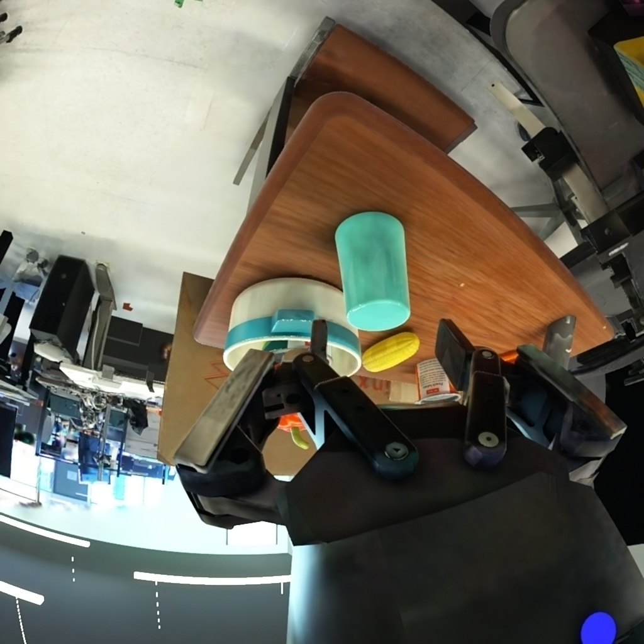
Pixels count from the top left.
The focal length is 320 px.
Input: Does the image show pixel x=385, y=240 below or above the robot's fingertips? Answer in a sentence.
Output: Pixel x=385, y=240 appears above the robot's fingertips in the image.
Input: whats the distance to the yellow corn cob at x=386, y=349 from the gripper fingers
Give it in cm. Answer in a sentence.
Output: The yellow corn cob at x=386, y=349 lies roughly 19.4 centimetres from the fingertips.
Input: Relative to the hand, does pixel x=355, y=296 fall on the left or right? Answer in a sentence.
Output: In this image, pixel x=355, y=296 sits on the gripper's left.
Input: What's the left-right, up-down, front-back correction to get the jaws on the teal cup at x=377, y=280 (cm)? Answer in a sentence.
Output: Seen from the gripper's frame, the fingertips reach the teal cup at x=377, y=280 by moving 0.2 centimetres to the left, 2.4 centimetres up and 1.8 centimetres forward.
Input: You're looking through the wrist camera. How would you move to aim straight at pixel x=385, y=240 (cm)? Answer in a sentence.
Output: Getting the TCP in line with pixel x=385, y=240 takes 0.6 centimetres to the right and 4.3 centimetres up.
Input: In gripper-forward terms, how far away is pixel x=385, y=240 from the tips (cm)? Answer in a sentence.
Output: The axial distance from the jaws to pixel x=385, y=240 is 4.0 centimetres.
